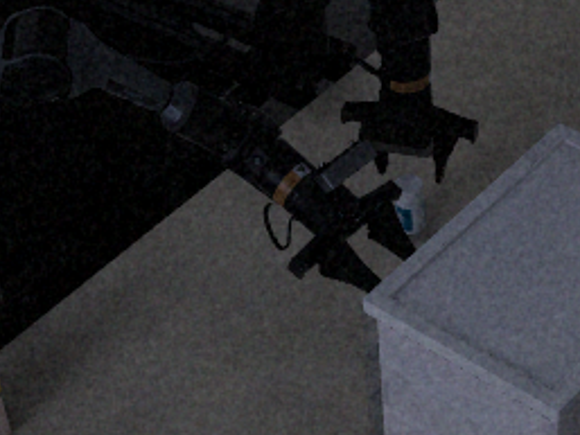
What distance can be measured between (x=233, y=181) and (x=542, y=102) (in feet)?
1.40

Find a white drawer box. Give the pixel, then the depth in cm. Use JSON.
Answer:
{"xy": [506, 397], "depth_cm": 187.1}

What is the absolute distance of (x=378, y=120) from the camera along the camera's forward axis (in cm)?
216.4

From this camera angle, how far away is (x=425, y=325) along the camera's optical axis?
1.92m

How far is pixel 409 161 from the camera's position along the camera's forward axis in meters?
2.45

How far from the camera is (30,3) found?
9.061 ft

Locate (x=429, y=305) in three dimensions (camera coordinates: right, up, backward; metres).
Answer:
(0.144, -0.090, -1.942)

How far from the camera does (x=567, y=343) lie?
6.202 ft

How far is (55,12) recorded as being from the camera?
6.613 feet

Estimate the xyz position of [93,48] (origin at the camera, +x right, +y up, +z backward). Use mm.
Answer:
(-208, 179, -2003)

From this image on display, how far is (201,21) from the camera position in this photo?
2.70 m

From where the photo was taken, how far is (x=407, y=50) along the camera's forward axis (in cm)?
213.1

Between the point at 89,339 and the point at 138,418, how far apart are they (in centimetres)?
14.3
